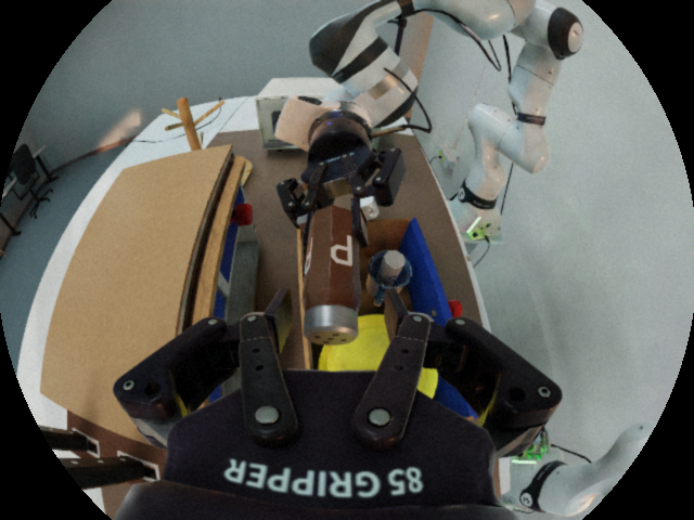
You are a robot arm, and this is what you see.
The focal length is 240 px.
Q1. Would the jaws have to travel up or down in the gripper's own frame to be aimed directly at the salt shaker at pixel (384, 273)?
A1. down

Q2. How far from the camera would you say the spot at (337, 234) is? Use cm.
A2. 15.7 cm

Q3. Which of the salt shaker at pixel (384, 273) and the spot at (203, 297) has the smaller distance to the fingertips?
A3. the spot at (203, 297)

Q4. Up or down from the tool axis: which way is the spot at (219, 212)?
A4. up

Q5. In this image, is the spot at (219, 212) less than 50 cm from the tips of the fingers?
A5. yes

